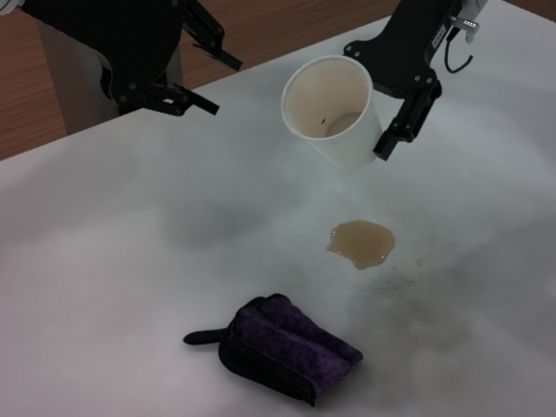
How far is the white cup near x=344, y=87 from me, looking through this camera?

20.5 inches.

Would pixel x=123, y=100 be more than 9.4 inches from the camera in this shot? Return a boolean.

True

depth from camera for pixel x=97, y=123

39.1 inches.

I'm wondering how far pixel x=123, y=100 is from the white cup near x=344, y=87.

7.4 inches.

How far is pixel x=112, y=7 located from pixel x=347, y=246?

14.9 inches.

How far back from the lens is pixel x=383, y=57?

21.0 inches.

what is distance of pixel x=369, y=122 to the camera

19.0 inches.

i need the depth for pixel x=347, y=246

27.0 inches.

